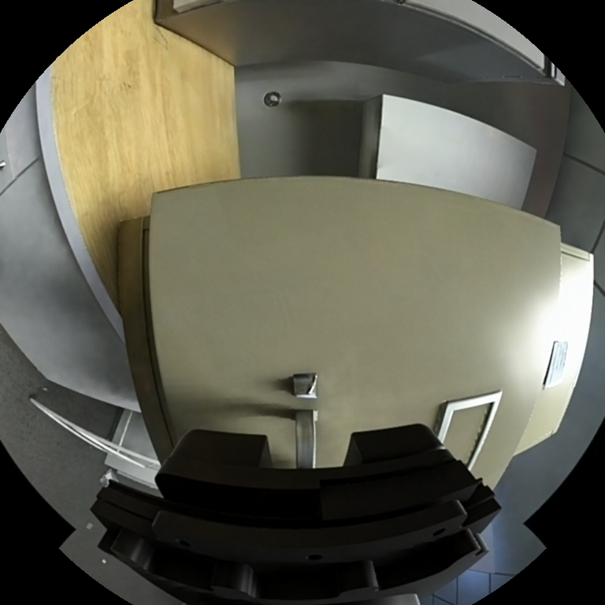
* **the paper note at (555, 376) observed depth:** 22.1 cm
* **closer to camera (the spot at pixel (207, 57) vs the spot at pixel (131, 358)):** the spot at pixel (131, 358)
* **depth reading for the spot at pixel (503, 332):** 11.9 cm
